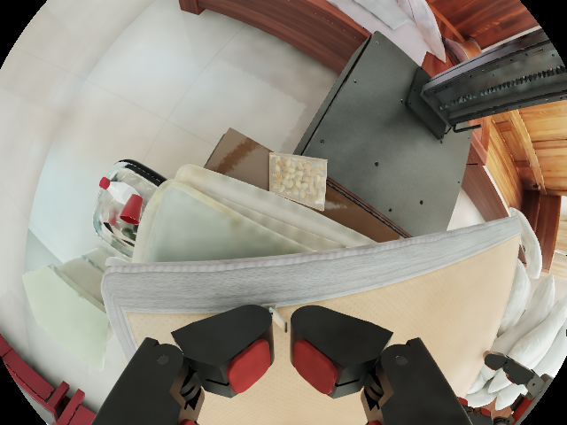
Please compare the spot at x=137, y=249 and the spot at x=375, y=314 and say which is nearer to the camera. The spot at x=375, y=314.
What's the depth to the spot at x=66, y=114? Use centimeters. 61 cm.
What's the camera's distance to the spot at x=174, y=61? Use centimeters. 72 cm.
Guess how far the spot at x=399, y=221 is from the lens. Use centimeters. 51 cm.
